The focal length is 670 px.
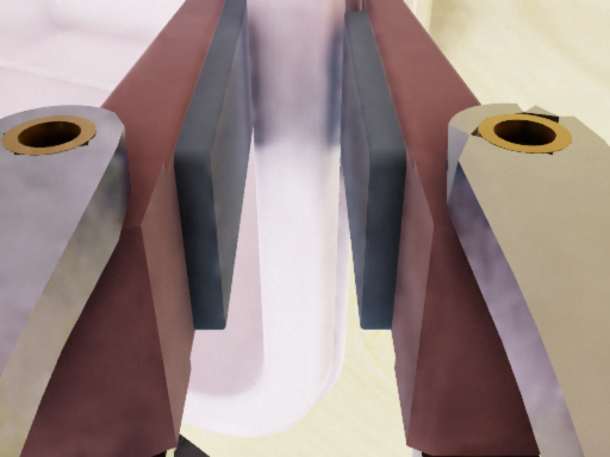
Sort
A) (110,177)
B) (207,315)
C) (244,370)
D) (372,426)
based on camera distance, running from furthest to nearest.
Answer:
(372,426) > (244,370) > (207,315) > (110,177)

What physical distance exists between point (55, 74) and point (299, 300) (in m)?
0.18

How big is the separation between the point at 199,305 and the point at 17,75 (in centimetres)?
22.0

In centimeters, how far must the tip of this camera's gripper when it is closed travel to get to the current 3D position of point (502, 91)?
17.7

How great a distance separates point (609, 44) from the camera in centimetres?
23.9

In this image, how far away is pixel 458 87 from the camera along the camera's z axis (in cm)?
6.5

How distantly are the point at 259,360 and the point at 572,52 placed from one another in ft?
0.58

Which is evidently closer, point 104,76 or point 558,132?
point 558,132

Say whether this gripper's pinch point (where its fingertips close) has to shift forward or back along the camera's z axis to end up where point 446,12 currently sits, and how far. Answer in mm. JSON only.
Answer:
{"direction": "forward", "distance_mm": 150}

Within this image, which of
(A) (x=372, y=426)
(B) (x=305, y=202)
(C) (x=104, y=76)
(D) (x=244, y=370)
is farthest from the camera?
(A) (x=372, y=426)

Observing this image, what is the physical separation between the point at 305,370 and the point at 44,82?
0.576 feet

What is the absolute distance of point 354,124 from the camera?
0.235ft

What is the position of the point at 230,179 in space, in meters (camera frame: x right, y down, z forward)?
(-0.008, -0.005, 0.071)

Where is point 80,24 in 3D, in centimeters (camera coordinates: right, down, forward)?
(-9.4, -8.5, 28.1)

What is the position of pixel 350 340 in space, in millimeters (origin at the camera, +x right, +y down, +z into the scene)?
(25, 62, 370)

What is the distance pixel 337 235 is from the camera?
0.11 metres

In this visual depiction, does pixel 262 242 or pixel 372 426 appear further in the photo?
pixel 372 426

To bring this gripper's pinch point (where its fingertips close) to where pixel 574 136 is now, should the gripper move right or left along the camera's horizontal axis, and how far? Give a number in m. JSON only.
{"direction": "right", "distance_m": 0.019}

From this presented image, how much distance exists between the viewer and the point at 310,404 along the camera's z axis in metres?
0.12

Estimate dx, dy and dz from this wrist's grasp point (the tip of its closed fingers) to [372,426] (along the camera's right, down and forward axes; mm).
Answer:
(41, 146, 291)

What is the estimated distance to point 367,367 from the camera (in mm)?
375

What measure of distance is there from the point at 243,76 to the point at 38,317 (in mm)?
62

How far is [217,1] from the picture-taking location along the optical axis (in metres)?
0.09

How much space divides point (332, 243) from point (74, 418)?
61 mm

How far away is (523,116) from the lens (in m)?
0.05

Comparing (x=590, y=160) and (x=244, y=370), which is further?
(x=244, y=370)

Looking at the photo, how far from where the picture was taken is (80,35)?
0.904 ft
